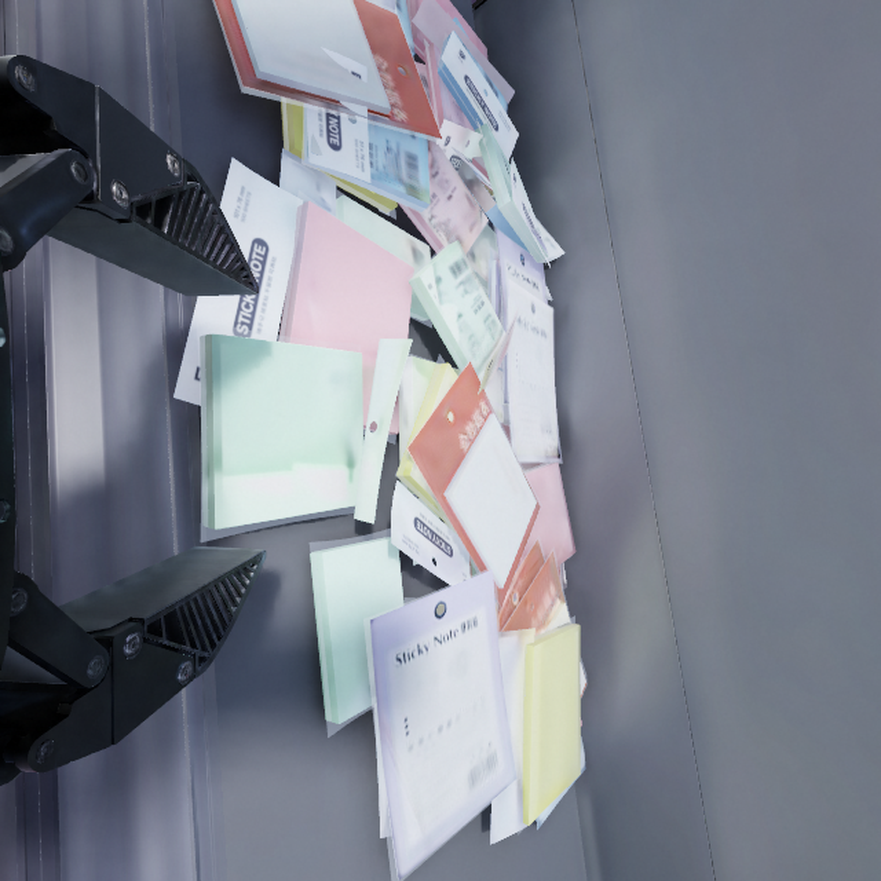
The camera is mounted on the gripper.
the green note pack @ (315, 452) lateral displacement from the jaws: 1.3 cm to the right
Cam view up-or-down from the tool axis for the red note pack @ (270, 62): up
fingertip-to-blue note pack @ (398, 157) distance: 19.1 cm
